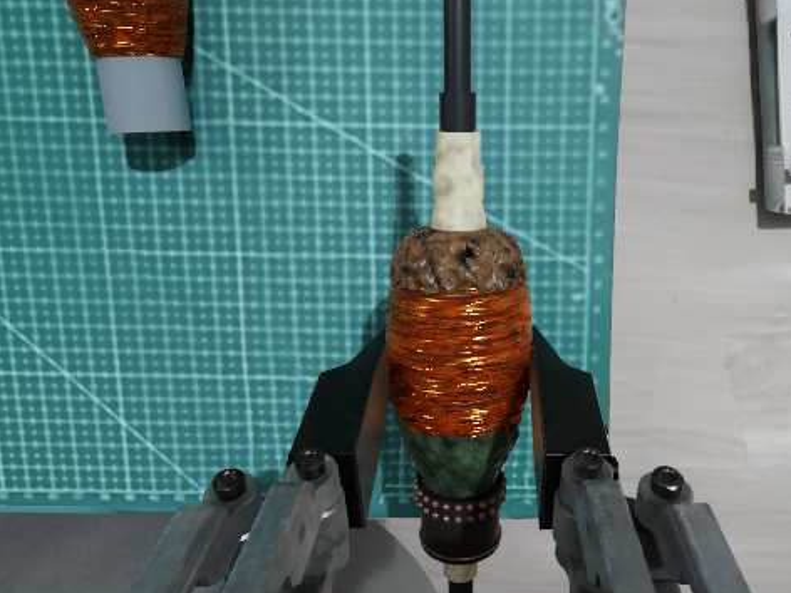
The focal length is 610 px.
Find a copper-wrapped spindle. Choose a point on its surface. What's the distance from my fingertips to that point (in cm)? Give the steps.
Where the fingertips would meet: pixel (460, 329), depth ~ 17.1 cm
Copper-wrapped spindle: pixel (433, 304), depth ~ 14.0 cm
Ahead = object depth - fingertip depth = 14.0 - 17.1 = -3.1 cm
Right of the fingertips ~ -0.5 cm
Down from the fingertips ~ -0.9 cm
Straight-line distance = sqrt(ahead**2 + right**2 + down**2) = sqrt((-3.1)**2 + (-0.5)**2 + (-0.9)**2) = 3.3 cm
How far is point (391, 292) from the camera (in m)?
0.15
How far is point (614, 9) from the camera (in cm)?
21.2
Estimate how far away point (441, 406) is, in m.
0.14
